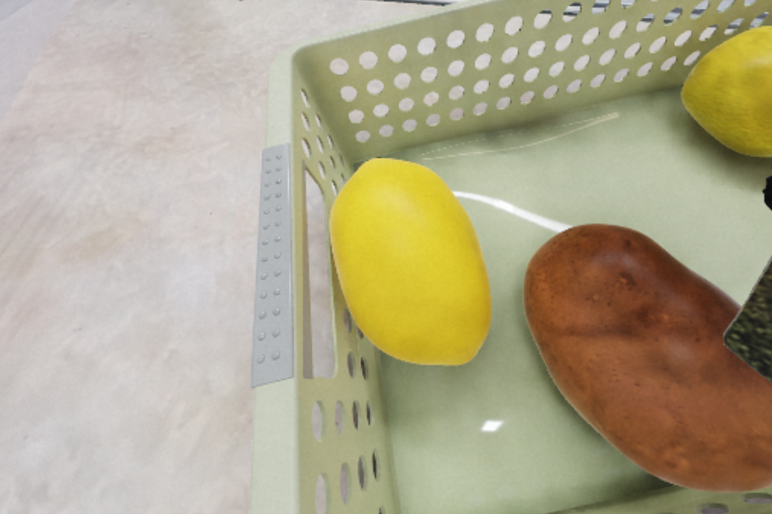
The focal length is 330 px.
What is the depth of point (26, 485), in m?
0.151
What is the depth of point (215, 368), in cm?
16.7
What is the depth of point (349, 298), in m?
0.118
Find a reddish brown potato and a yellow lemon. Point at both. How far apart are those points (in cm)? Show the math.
Reddish brown potato: at (684, 426), depth ≈ 9.0 cm
Yellow lemon: at (396, 292), depth ≈ 10.8 cm
Difference across the image ≈ 8.5 cm
Depth difference = 10.8 - 9.0 = 1.8 cm
Distance = sqrt(difference across the image^2 + depth difference^2) = sqrt(8.5^2 + 1.8^2) = 8.7 cm
